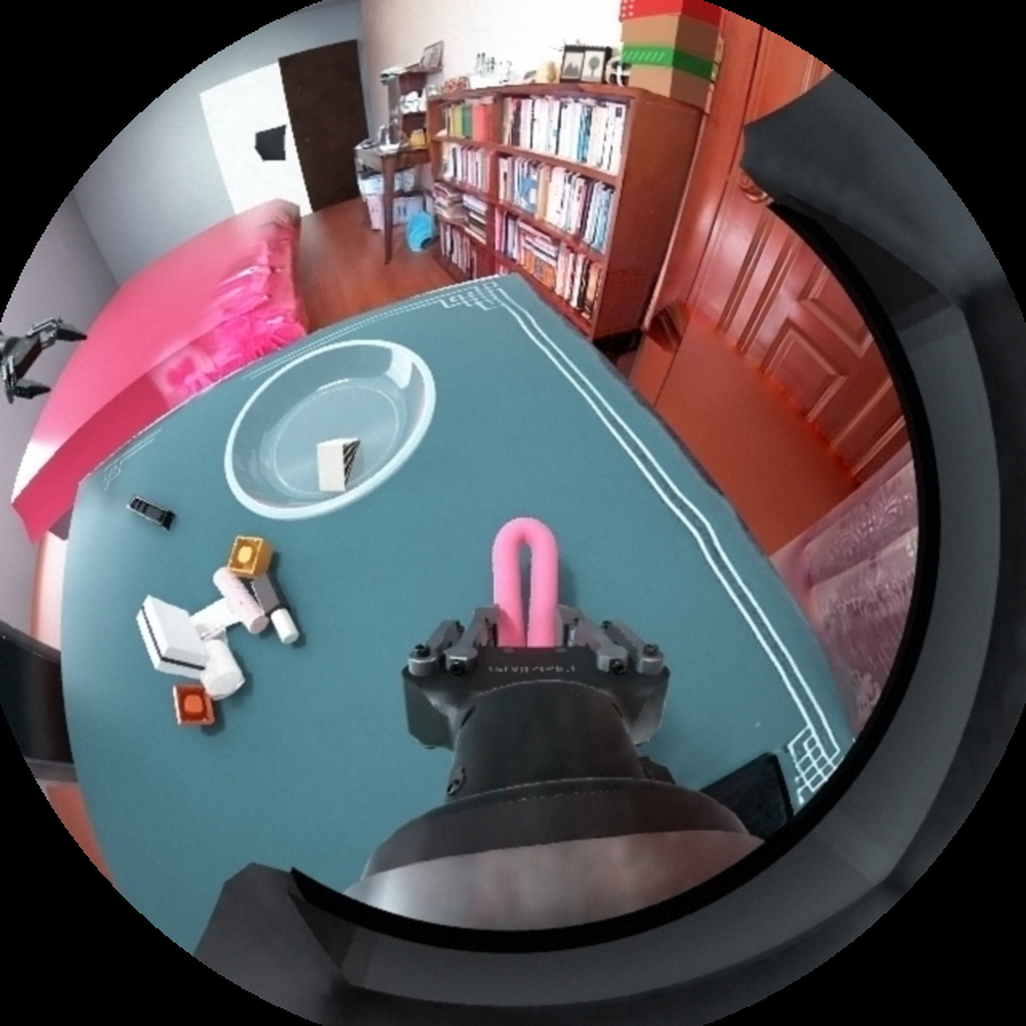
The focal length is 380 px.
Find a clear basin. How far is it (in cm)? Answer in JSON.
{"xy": [351, 398], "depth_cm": 37.9}
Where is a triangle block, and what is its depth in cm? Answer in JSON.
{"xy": [332, 454], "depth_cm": 31.0}
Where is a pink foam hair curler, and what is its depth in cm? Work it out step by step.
Position in the image: (504, 549)
Opposite edges: (493, 581), (557, 581)
Size in pixels = 557 − 493 = 64 px
Actual size ≈ 4.0 cm
Distance = focal length × actual size / size in pixels = 380 × 4.0 / 64 = 23.8 cm
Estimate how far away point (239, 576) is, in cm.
27.5
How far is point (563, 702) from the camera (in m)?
0.079
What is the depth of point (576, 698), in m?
0.083
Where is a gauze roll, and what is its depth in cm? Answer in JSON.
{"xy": [230, 675], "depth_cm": 21.6}
